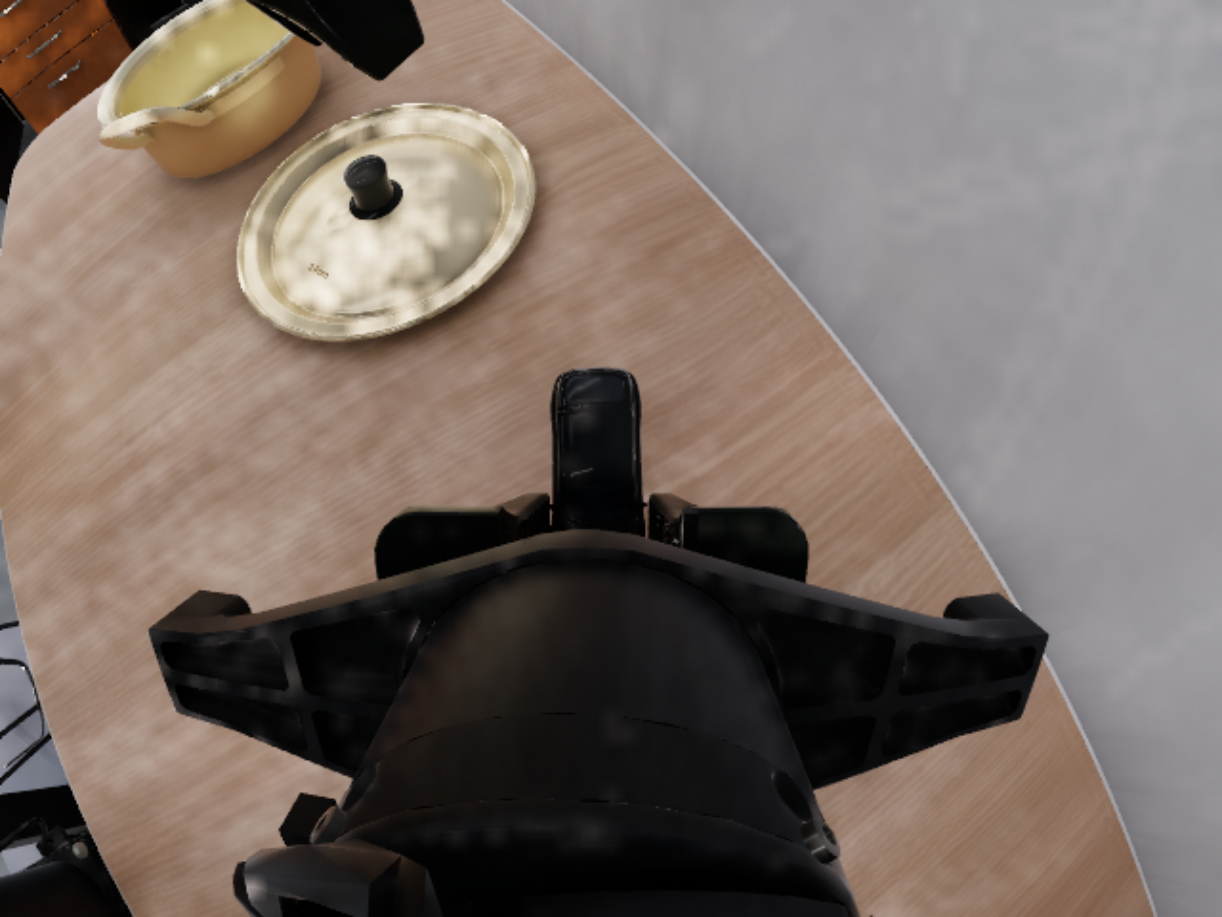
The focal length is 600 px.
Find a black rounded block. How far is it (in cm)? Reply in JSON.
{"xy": [587, 495], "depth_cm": 16.6}
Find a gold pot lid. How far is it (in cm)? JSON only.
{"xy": [325, 232], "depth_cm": 26.3}
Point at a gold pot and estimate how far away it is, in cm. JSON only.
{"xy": [174, 88], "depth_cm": 29.6}
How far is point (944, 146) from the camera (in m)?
0.156
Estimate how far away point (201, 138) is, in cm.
25.9
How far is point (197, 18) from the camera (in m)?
0.270
